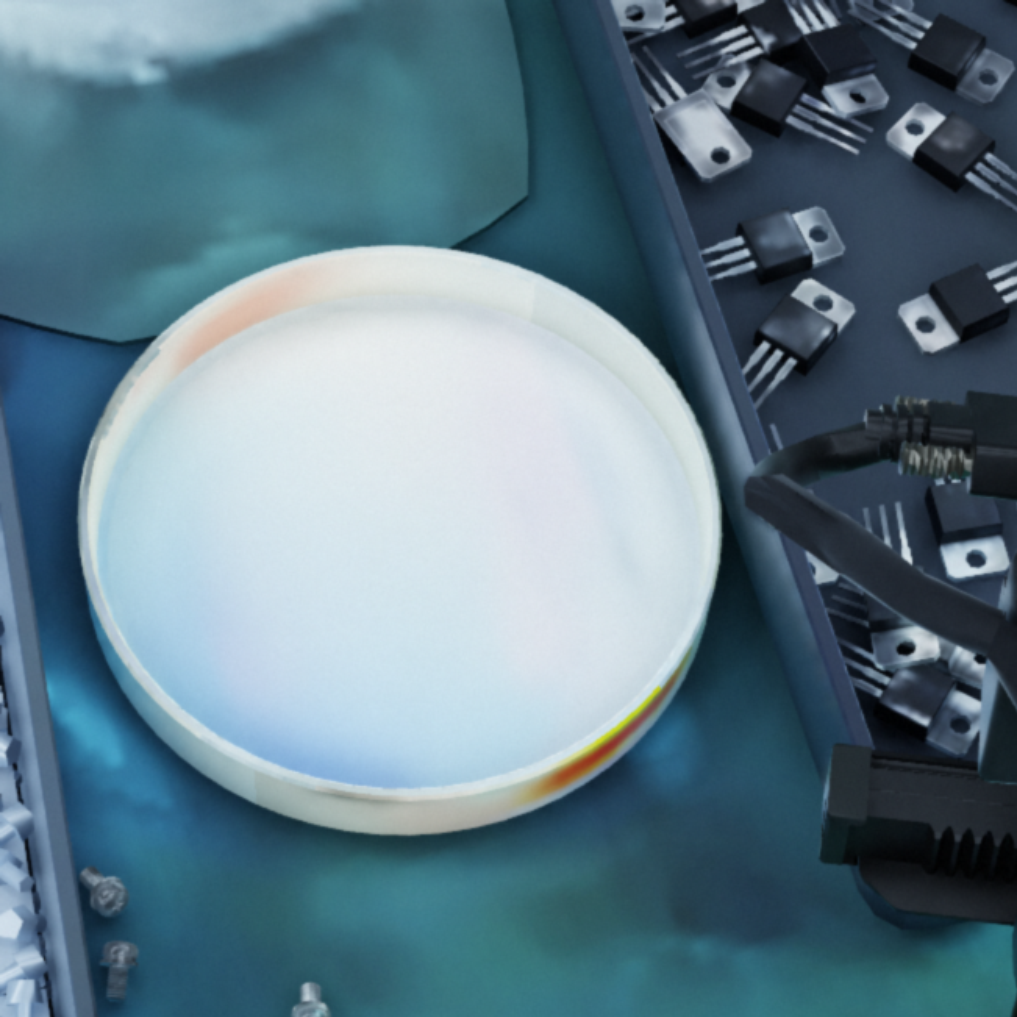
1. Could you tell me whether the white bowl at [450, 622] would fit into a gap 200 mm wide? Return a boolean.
True
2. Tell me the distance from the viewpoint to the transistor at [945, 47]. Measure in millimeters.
That's 774 mm.
